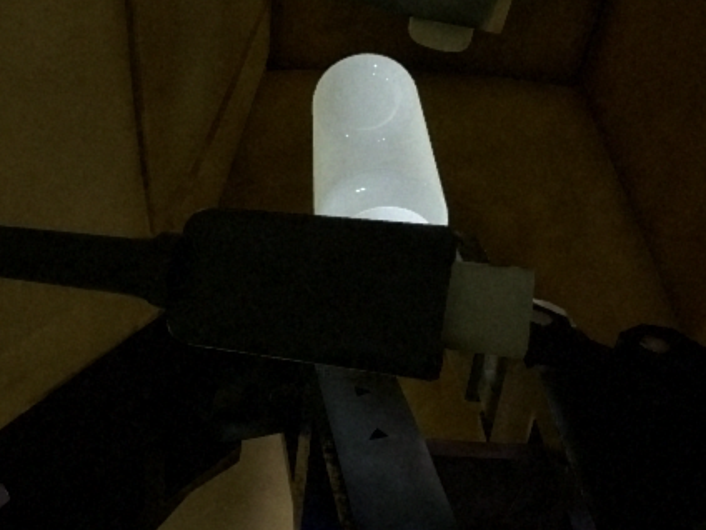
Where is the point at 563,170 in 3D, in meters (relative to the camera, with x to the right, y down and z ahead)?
(0.082, -0.038, 0.300)

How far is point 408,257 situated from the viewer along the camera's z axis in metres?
0.069

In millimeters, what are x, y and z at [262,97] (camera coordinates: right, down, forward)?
(-43, -78, 336)

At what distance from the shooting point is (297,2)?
33.6 centimetres

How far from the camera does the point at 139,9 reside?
0.529ft

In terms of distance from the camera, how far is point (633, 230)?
26.9 cm

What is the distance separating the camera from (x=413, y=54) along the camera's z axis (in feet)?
1.150

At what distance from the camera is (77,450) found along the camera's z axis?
0.088m

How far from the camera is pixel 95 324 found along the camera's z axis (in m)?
0.193

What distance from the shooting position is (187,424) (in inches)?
5.01

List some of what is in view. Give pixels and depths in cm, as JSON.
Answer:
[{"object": "translucent white bottle", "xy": [365, 147], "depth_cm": 18.4}]

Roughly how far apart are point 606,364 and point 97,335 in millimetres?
129
